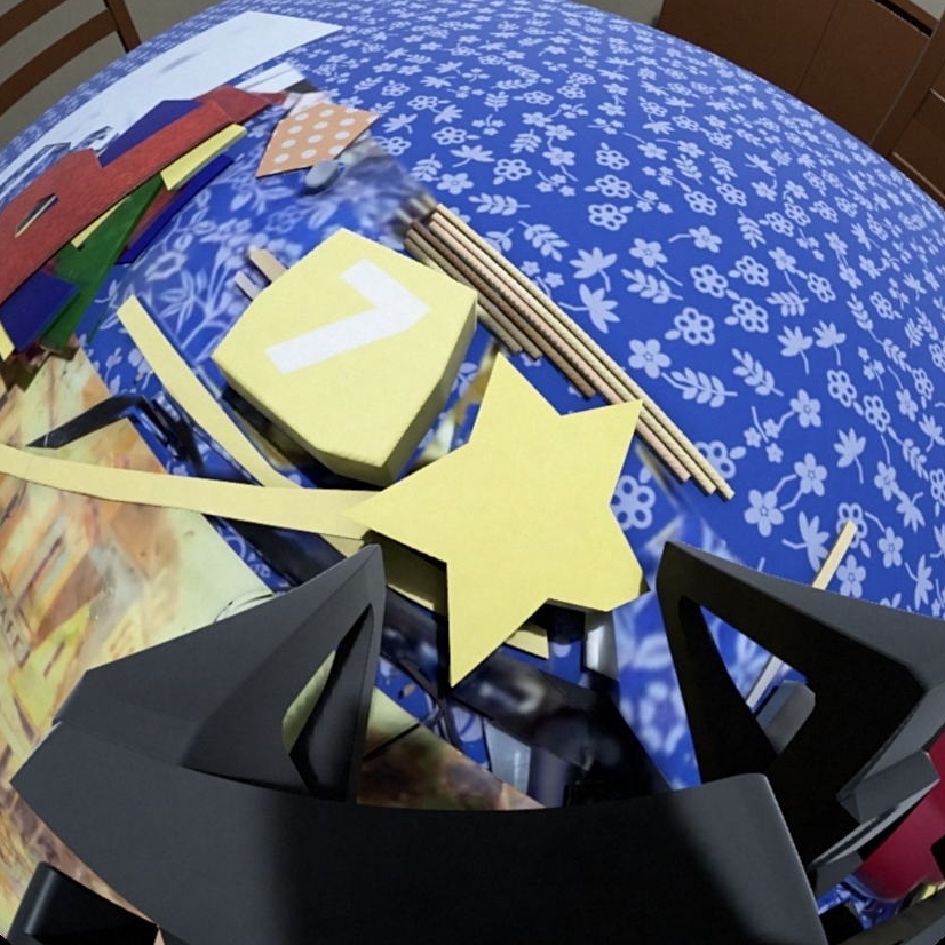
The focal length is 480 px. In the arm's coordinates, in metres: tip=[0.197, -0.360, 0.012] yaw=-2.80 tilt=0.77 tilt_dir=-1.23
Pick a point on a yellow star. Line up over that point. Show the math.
Yellow star: at (501, 493)
Where the gripper would land: (522, 571)
Offset right in the picture ≈ -0.004 m
Offset up in the picture ≈ 0.021 m
Picture right, in the arm's axes = (cos(yaw), sin(yaw)) = (cos(-2.80), sin(-2.80)) = (-0.942, -0.335)
Picture up, in the arm's axes = (-sin(yaw), cos(yaw)) = (0.335, -0.942)
Move = offset right × picture right + offset up × picture up = -0.004 × (-0.942, -0.335) + 0.021 × (0.335, -0.942) = (0.011, -0.018) m
New position = tip + move = (0.197, -0.360) + (0.011, -0.018) = (0.208, -0.378) m
Length of the move = √(0.011² + (-0.018)²) = 0.021 m
Lined up before moving (within 0.02 m)? 0.021 ≥ 0.02, so no
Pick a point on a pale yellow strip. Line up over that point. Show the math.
Pale yellow strip: at (308, 508)
Where the gripper would land: (522, 571)
Offset right in the picture ≈ -0.065 m
Offset up in the picture ≈ 0.021 m
Picture right, in the arm's axes = (cos(yaw), sin(yaw)) = (cos(-2.80), sin(-2.80)) = (-0.942, -0.335)
Picture up, in the arm's axes = (-sin(yaw), cos(yaw)) = (0.335, -0.942)
Move = offset right × picture right + offset up × picture up = -0.065 × (-0.942, -0.335) + 0.021 × (0.335, -0.942) = (0.068, 0.002) m
New position = tip + move = (0.197, -0.360) + (0.068, 0.002) = (0.265, -0.358) m
Length of the move = √(0.068² + 0.002²) = 0.068 m
Lined up before moving (within 0.02 m)? 0.068 ≥ 0.02, so no
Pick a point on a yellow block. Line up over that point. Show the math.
Yellow block: at (347, 394)
Where the gripper would land: (522, 571)
Offset right in the picture ≈ -0.051 m
Offset up in the picture ≈ 0.054 m
Picture right, in the arm's axes = (cos(yaw), sin(yaw)) = (cos(-2.80), sin(-2.80)) = (-0.942, -0.335)
Picture up, in the arm's axes = (-sin(yaw), cos(yaw)) = (0.335, -0.942)
Move = offset right × picture right + offset up × picture up = -0.051 × (-0.942, -0.335) + 0.054 × (0.335, -0.942) = (0.066, -0.034) m
New position = tip + move = (0.197, -0.360) + (0.066, -0.034) = (0.263, -0.394) m
Length of the move = √(0.066² + (-0.034)²) = 0.074 m
Lined up before moving (within 0.02 m)? 0.074 ≥ 0.02, so no
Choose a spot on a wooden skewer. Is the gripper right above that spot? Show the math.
Wooden skewer: at (449, 228)
Where the gripper would land: (522, 571)
Offset right in the picture ≈ -0.022 m
Offset up in the picture ≈ 0.146 m
Picture right, in the arm's axes = (cos(yaw), sin(yaw)) = (cos(-2.80), sin(-2.80)) = (-0.942, -0.335)
Picture up, in the arm's axes = (-sin(yaw), cos(yaw)) = (0.335, -0.942)
Move = offset right × picture right + offset up × picture up = -0.022 × (-0.942, -0.335) + 0.146 × (0.335, -0.942) = (0.070, -0.130) m
New position = tip + move = (0.197, -0.360) + (0.070, -0.130) = (0.267, -0.490) m
Length of the move = √(0.070² + (-0.130)²) = 0.148 m
Lined up (within 0.02 m)? 0.148 ≥ 0.02, so no
